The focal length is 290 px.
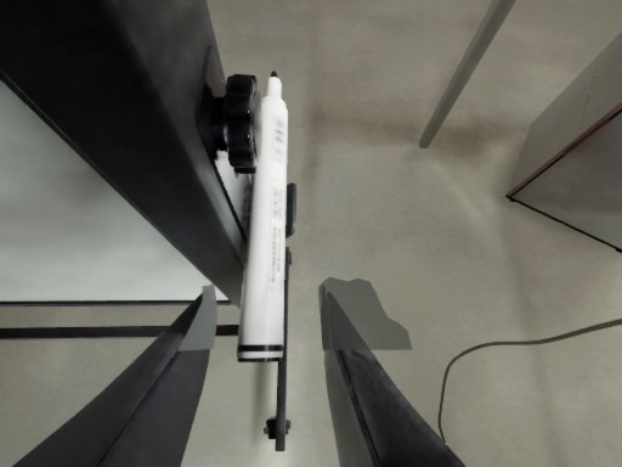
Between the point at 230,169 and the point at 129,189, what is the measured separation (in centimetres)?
2.9

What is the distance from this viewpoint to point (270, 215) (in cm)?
11.3

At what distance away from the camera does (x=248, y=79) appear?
0.067 meters

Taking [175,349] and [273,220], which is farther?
[273,220]

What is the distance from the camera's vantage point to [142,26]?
4.0cm

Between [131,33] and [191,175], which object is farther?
[191,175]

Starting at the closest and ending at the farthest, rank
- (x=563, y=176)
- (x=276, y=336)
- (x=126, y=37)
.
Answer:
(x=126, y=37) < (x=276, y=336) < (x=563, y=176)

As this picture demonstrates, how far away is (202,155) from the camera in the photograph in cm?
6.6

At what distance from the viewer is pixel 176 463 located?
78 mm

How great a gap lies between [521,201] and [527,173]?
118 mm

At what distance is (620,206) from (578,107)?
328 millimetres

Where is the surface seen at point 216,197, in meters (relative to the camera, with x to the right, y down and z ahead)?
(-0.025, -0.010, 0.079)

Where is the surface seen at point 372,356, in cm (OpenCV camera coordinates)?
(1.6, 3.2, 7.6)

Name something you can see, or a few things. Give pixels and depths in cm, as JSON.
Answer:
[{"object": "marker pen", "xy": [270, 286], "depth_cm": 10.4}]

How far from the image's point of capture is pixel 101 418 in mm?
58

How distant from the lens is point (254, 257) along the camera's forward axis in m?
0.107

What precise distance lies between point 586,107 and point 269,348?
1.186 metres

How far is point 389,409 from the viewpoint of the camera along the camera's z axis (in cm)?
6.2
